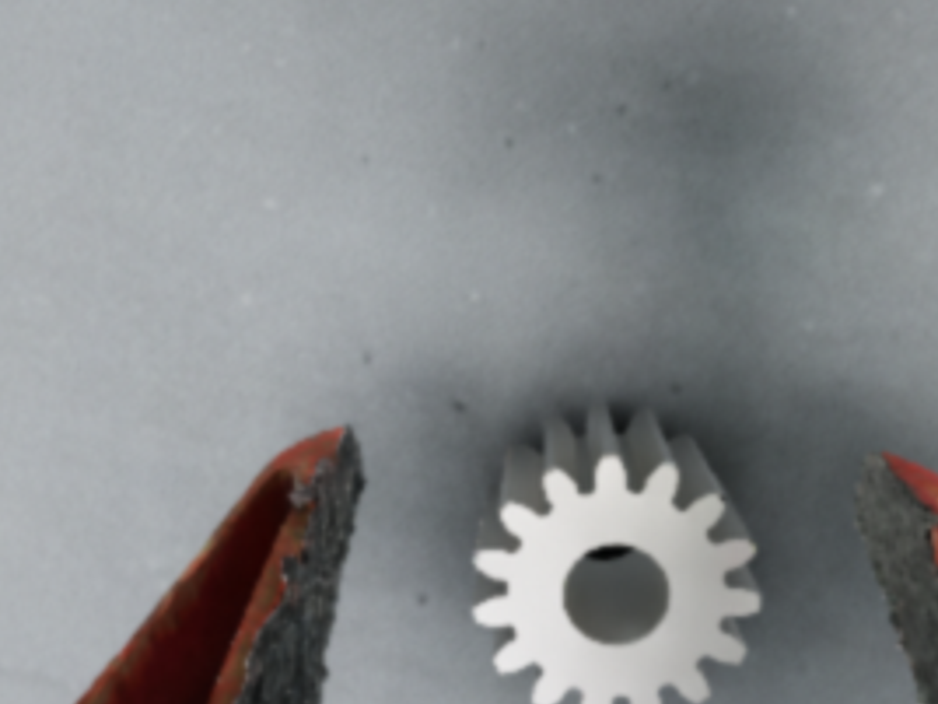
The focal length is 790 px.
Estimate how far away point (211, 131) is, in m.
0.134
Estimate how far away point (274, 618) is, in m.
0.063
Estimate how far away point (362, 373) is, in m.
0.138
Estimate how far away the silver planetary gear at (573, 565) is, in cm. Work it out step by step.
True size ~ 3.9 cm
Edge pixels: (476, 565), (744, 565)
Size in the image = 744 - 476 = 268 px
Distance = focal length * true size / size in the image = 790 * 3.9 / 268 = 11.5 cm
